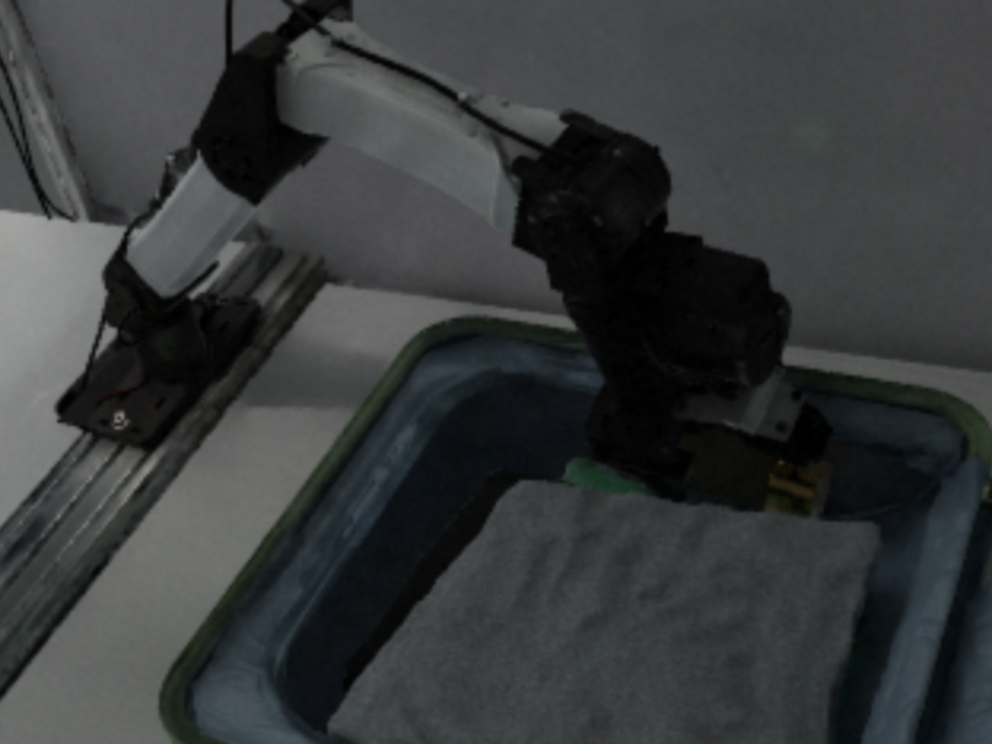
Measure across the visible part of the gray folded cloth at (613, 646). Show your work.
Real span ≈ 24.2 cm
Edges: (430, 591), (835, 714)
Span in the image = √((835 − 430)² + (714 − 591)²) = 423 px
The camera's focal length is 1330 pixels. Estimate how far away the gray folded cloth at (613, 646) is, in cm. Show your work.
Distance from the camera = focal length × real span ÷ span in the image = 1330 × 24.2 ÷ 423 = 76.1 cm
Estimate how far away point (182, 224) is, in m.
1.010
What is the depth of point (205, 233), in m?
1.000
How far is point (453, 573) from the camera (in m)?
0.827
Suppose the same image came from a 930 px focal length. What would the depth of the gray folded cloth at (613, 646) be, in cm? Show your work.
Distance from the camera = focal length × real span ÷ span in the image = 930 × 24.2 ÷ 423 = 53.2 cm
